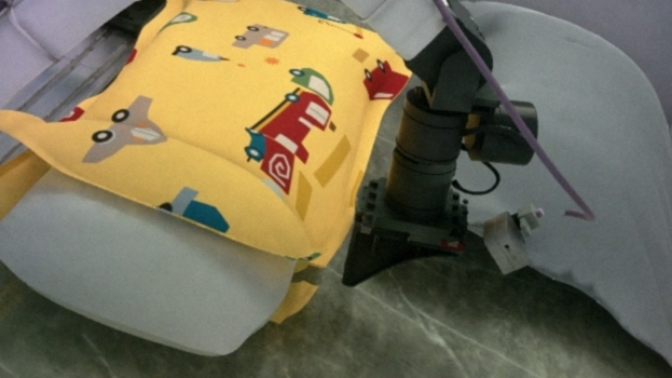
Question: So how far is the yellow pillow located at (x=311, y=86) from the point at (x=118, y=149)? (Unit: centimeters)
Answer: 26.2 cm

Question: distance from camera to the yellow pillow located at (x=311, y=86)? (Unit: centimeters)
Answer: 121.9 cm

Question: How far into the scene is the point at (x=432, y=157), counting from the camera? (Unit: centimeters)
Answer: 101.0 cm

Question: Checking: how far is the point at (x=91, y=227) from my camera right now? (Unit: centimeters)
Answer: 96.7 cm

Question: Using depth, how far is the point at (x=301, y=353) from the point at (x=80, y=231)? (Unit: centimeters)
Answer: 22.7 cm

